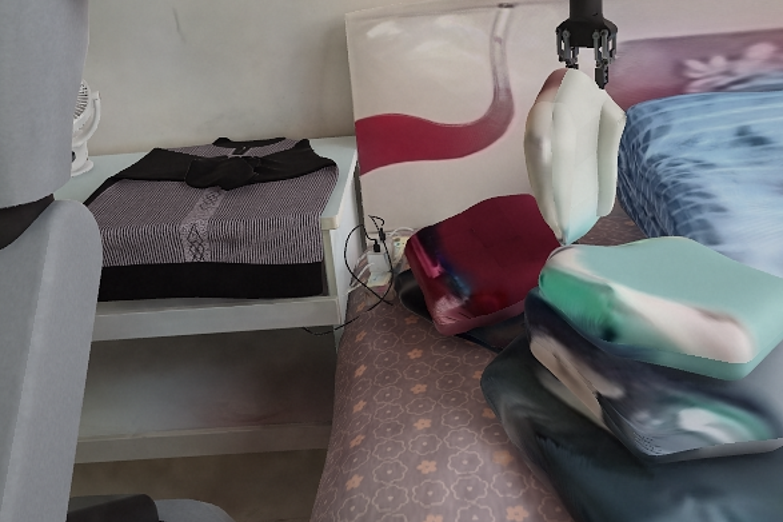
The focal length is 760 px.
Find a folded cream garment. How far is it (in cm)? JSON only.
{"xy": [571, 180], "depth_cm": 113.9}
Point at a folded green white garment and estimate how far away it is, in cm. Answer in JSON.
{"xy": [715, 293], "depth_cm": 93.7}
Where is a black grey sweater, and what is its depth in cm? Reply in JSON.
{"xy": [196, 194], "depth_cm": 147.5}
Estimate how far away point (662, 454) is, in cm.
81.7
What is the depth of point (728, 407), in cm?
84.5
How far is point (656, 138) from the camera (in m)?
1.505
